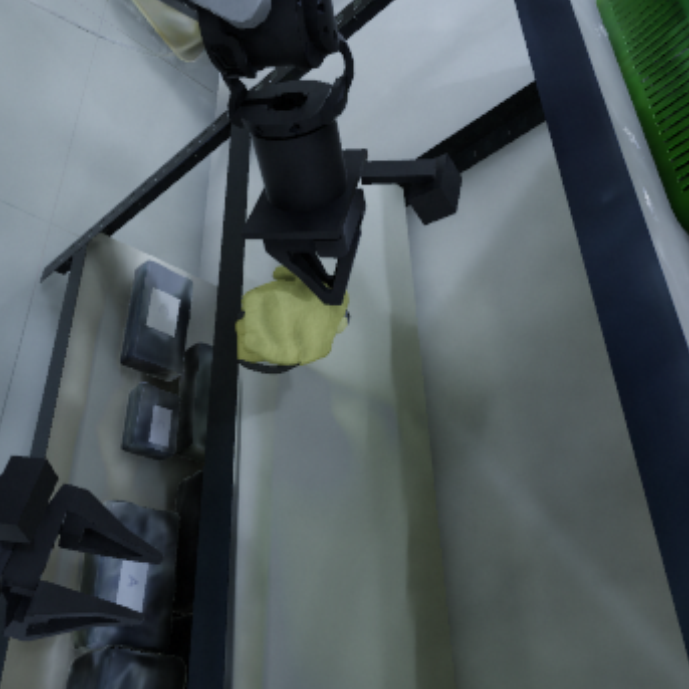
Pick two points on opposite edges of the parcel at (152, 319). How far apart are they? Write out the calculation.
Actual size ~ 9.7 cm
Endpoints: (128, 315), (188, 325)
Size in the image = sqrt((188 - 128)**2 + (325 - 315)**2) = 61 px
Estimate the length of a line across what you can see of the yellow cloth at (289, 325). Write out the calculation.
Actual size ~ 7.9 cm
Endpoints: (241, 308), (333, 342)
Size in the image = sqrt((333 - 241)**2 + (342 - 308)**2) = 98 px
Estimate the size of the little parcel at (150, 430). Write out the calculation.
Actual size ~ 10.5 cm
Endpoints: (147, 457), (157, 387)
Size in the image = sqrt((157 - 147)**2 + (457 - 387)**2) = 71 px
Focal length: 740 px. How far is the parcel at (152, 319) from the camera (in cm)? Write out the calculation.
Distance from the camera = focal length * actual size / size in the image = 740 * 9.7 / 61 = 117.7 cm
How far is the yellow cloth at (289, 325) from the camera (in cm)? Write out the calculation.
Distance from the camera = focal length * actual size / size in the image = 740 * 7.9 / 98 = 59.7 cm
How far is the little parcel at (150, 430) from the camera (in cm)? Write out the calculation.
Distance from the camera = focal length * actual size / size in the image = 740 * 10.5 / 71 = 109.4 cm
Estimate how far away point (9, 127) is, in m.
1.366
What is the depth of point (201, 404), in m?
1.153
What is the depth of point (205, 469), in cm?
71.7
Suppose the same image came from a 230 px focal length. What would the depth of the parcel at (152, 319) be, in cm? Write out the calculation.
Distance from the camera = focal length * actual size / size in the image = 230 * 9.7 / 61 = 36.6 cm
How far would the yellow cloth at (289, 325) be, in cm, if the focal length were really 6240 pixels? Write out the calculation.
Distance from the camera = focal length * actual size / size in the image = 6240 * 7.9 / 98 = 503.0 cm
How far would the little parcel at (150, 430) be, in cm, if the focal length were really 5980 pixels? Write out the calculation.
Distance from the camera = focal length * actual size / size in the image = 5980 * 10.5 / 71 = 884.4 cm
